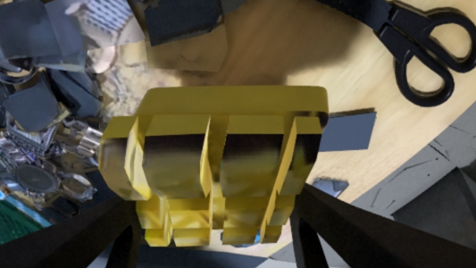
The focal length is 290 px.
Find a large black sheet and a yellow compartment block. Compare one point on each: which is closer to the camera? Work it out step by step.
Large black sheet: at (156, 260), depth: about 32.5 cm
Yellow compartment block: at (259, 155), depth: about 7.4 cm
Comparison: 7.4 < 32.5
Answer: yellow compartment block
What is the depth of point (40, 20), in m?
0.109
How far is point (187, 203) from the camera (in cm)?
9.5
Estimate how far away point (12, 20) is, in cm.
10.0
